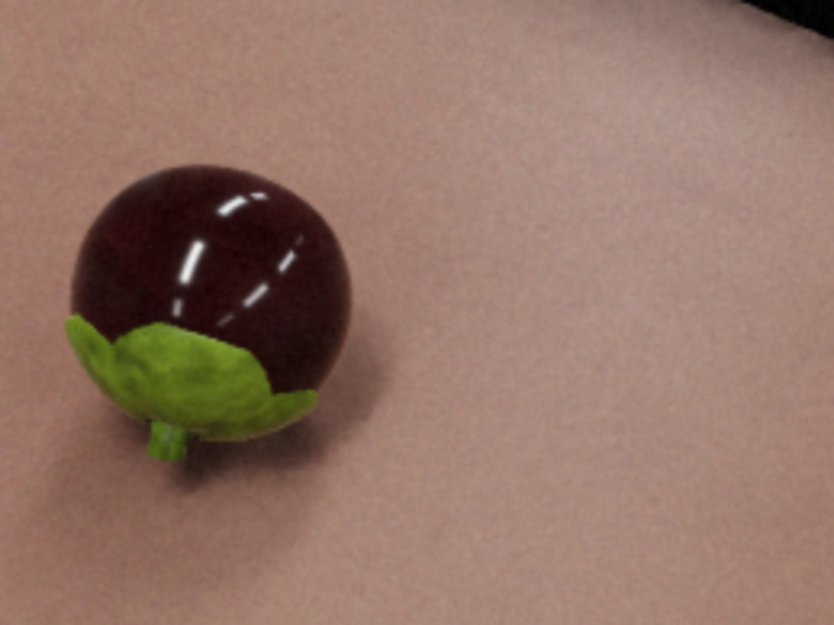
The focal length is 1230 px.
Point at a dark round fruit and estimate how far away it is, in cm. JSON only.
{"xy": [207, 262], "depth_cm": 23.7}
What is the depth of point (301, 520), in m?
0.263
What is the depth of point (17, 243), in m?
0.329
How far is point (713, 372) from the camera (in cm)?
30.8
